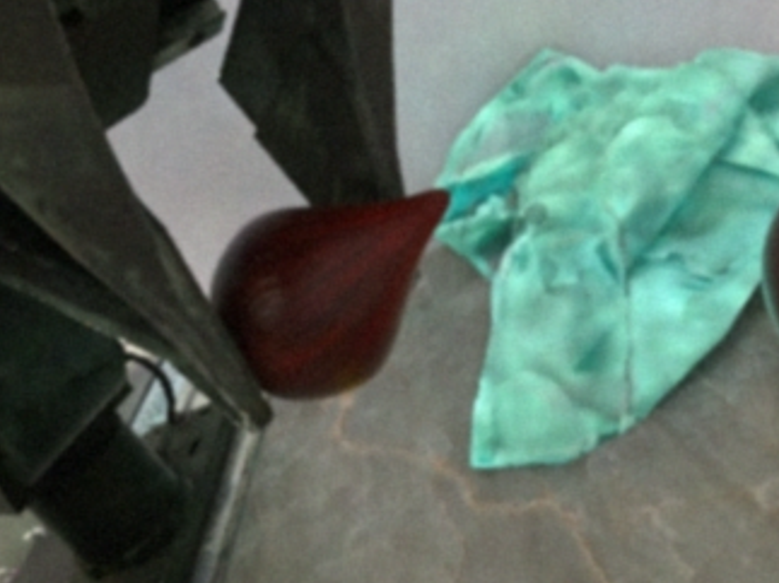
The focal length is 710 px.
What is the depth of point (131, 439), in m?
0.359
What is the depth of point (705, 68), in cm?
39.5
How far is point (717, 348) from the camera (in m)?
0.316
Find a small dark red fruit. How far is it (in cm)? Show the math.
Position in the image: (329, 331)
Edge pixels: (325, 205), (349, 392)
Size in pixels = √((349 − 325)² + (392 − 205)²) = 189 px
Physical size ≈ 4.4 cm
Depth = focal length × physical size ÷ size in pixels = 710 × 4.4 ÷ 189 = 16.5 cm
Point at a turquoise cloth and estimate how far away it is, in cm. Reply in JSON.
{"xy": [664, 227], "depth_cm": 34.7}
